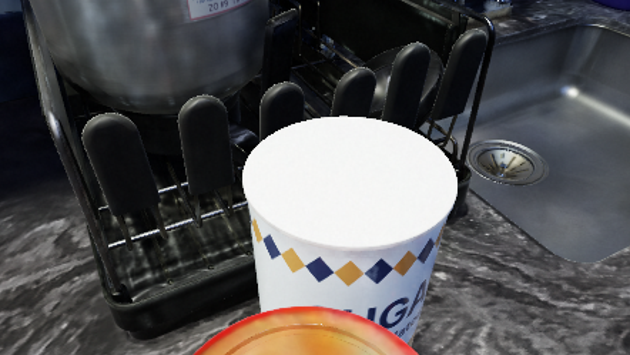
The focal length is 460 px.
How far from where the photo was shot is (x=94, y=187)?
0.417 meters

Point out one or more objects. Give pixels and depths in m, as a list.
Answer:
- white cylindrical canister (384, 221): 0.144 m

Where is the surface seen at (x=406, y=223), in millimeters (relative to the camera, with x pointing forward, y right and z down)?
(144, 28, 15)

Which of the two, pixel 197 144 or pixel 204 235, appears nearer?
pixel 197 144

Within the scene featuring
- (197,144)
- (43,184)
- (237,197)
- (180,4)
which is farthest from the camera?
(43,184)

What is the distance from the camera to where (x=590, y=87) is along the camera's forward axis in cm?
86.8

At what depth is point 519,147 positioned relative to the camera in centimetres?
77.7

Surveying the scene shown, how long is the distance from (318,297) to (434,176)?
5.8 centimetres

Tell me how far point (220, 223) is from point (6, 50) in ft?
1.230

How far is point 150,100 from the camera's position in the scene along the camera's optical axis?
30.7cm

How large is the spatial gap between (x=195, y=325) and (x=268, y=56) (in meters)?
0.190

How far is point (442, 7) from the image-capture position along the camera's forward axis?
363 millimetres

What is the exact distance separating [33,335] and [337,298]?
0.268 m

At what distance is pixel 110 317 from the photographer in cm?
32.2

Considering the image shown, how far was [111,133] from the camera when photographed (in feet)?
0.730

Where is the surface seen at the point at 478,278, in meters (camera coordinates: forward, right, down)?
(0.356, 0.127, 0.080)

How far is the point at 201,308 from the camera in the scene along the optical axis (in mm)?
313

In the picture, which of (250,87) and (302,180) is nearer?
(302,180)
